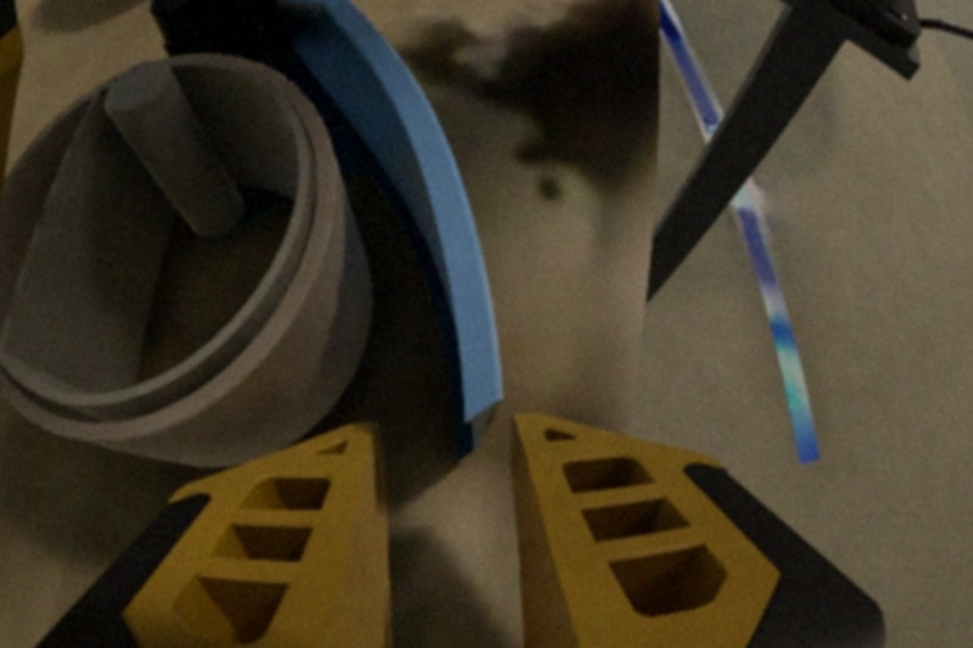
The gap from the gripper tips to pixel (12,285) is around 0.100 m.
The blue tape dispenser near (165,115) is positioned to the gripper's left.
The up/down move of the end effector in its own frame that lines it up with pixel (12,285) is 0.023 m up.
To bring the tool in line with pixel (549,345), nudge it right.
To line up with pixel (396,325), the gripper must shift left.
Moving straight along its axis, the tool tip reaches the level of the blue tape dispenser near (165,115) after 0.036 m.
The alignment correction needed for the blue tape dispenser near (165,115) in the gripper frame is 0.057 m left and 0.052 m up.
